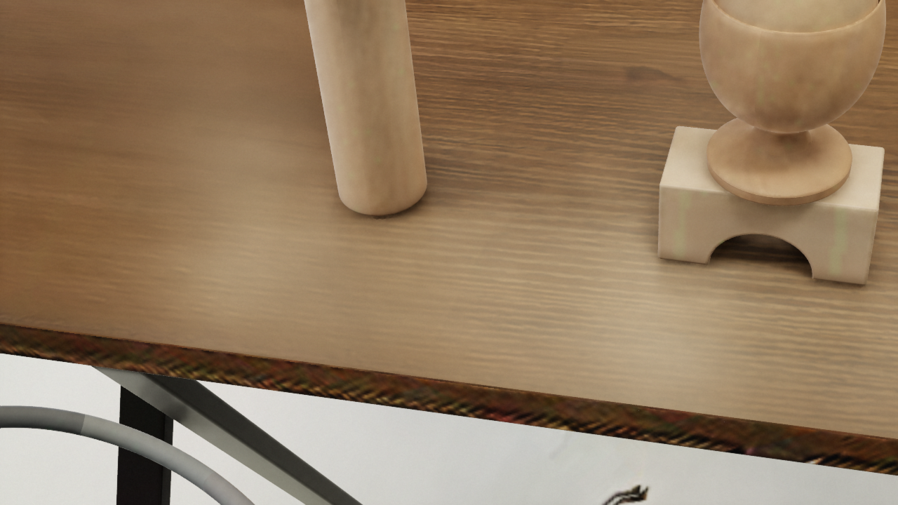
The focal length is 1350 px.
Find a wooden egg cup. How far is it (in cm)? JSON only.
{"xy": [765, 155], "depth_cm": 38.0}
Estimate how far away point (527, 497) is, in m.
1.22
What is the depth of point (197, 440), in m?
1.31
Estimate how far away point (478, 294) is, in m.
0.40
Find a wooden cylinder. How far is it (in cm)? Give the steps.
Location: (393, 153)
Edge pixels: (324, 110), (416, 99)
Size in the image = sqrt((416 - 324)^2 + (110 - 99)^2) = 93 px
True size: about 2.9 cm
Distance from the camera = focal length * true size / size in the image = 1350 * 2.9 / 93 = 42.1 cm
